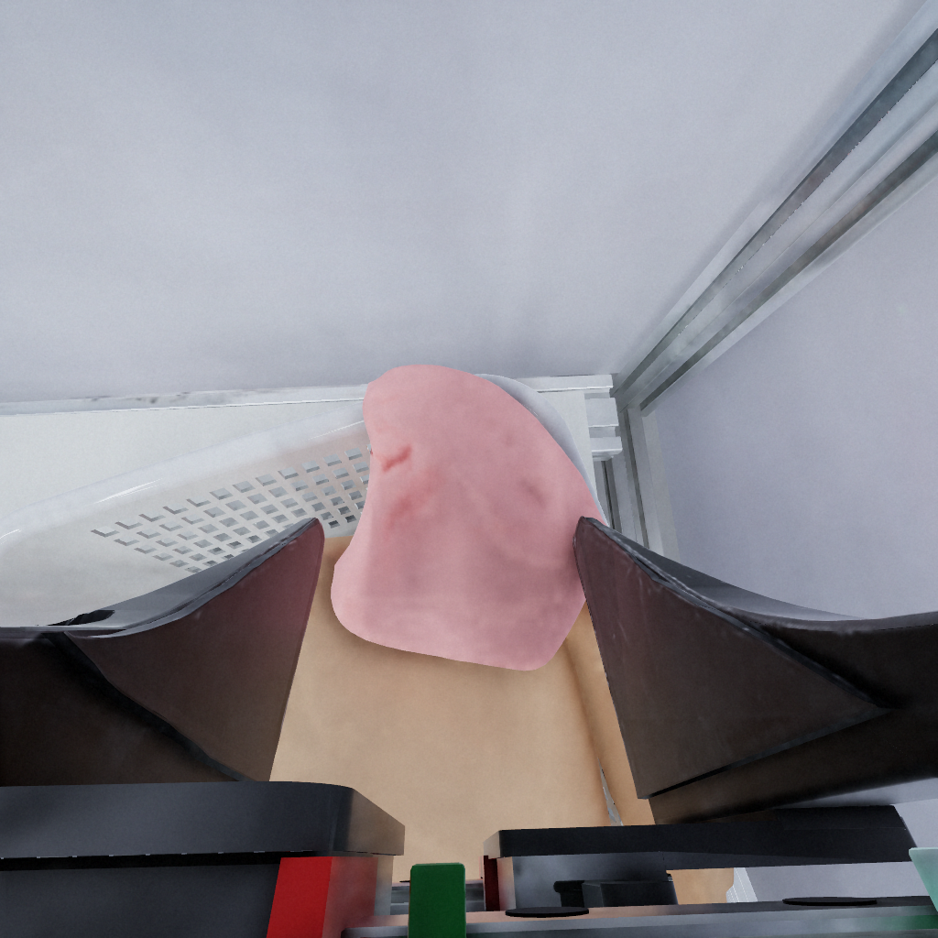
The gripper's remaining advance to be level with the white laundry basket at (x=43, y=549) is 2.4 cm.
To line up with the white laundry basket, the gripper must shift left.
The camera is separated from the point at (x=775, y=56) by 15.1 cm.
Centering the tool tip on the point at (x=77, y=114) calls for a sideways translation of 12.3 cm to the left.
Along the gripper's pointing direction, the point at (x=823, y=238) lies ahead of the fingertips by 11.1 cm.
